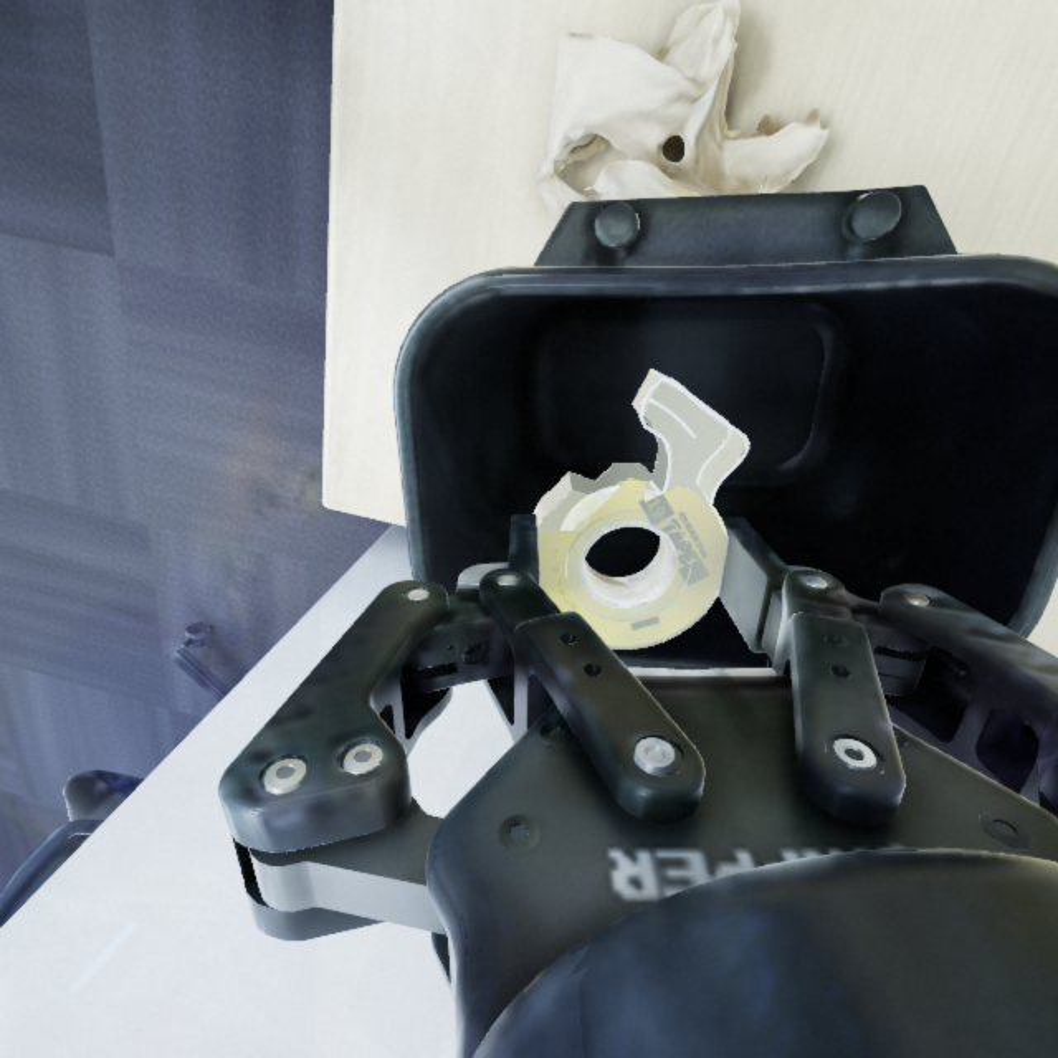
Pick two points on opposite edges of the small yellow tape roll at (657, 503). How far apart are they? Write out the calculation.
Actual span: about 4.5 cm
Opposite edges: (598, 476), (722, 581)
Span in pixels = sqrt((722 - 598)^2 + (581 - 476)^2) = 162 px
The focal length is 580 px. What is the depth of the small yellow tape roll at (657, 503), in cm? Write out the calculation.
Depth = focal length * actual span / span in pixels = 580 * 4.5 / 162 = 16.1 cm
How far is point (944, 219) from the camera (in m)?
0.267
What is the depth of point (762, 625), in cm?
13.8
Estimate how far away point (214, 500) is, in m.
1.390
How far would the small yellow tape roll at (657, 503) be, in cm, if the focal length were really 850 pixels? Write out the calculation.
Depth = focal length * actual span / span in pixels = 850 * 4.5 / 162 = 23.6 cm
